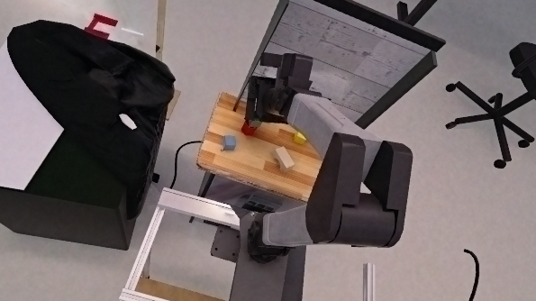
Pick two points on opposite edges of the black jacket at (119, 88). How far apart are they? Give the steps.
Actual size ≈ 32.5 cm
Opposite edges: (64, 130), (158, 60)
Size in pixels = √((158 - 64)² + (130 - 60)²) = 117 px
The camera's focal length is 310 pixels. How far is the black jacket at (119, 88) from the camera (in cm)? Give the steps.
Distance = focal length · actual size / size in pixels = 310 · 32.5 / 117 = 86.1 cm
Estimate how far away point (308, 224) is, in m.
0.368
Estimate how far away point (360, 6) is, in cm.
58.7
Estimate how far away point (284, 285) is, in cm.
63.1
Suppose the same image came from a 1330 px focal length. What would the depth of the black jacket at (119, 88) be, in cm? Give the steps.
Distance = focal length · actual size / size in pixels = 1330 · 32.5 / 117 = 369.4 cm
